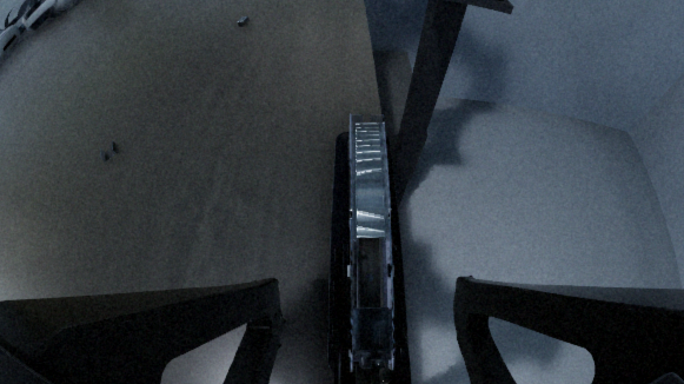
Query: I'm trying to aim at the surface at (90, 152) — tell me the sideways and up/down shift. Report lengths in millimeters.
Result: Left 210 mm; up 58 mm.
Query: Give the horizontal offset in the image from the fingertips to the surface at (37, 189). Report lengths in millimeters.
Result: Left 279 mm.
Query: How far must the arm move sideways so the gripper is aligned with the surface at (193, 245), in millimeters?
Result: Left 86 mm.
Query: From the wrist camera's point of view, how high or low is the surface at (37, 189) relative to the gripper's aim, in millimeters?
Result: Up 36 mm.
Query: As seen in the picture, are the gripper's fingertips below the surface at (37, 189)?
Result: Yes.
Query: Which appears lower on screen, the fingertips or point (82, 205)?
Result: The fingertips.
